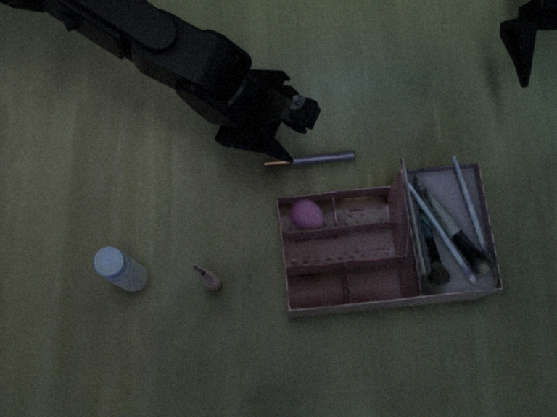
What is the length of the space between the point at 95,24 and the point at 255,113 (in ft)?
0.646

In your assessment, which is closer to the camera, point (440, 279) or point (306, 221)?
point (440, 279)

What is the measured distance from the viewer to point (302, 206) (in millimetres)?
854

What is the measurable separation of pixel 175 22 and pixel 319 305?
420 mm

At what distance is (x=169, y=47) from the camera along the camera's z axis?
64.6 cm

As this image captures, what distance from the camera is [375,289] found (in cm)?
86.4

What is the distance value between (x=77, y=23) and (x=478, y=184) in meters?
0.517

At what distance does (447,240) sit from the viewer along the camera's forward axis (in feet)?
2.539

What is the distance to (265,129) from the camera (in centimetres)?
72.6

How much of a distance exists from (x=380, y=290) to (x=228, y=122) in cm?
32.9

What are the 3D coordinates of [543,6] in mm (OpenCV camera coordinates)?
(310, -236, 730)

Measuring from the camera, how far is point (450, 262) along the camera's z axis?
0.782 metres

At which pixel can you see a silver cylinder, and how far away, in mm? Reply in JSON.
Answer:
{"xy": [331, 156], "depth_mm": 902}

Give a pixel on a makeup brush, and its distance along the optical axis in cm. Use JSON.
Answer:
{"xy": [469, 252], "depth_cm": 76.7}

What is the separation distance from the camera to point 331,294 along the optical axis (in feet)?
2.832

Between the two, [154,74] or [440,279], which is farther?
[440,279]

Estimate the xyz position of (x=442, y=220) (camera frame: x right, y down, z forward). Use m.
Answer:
(0.205, 0.015, 0.784)

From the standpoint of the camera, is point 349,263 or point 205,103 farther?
point 349,263

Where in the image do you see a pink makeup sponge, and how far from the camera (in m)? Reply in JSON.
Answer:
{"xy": [304, 209], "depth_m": 0.852}

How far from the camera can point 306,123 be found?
678mm

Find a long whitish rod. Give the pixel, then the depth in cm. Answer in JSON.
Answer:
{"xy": [469, 275], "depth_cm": 77.0}
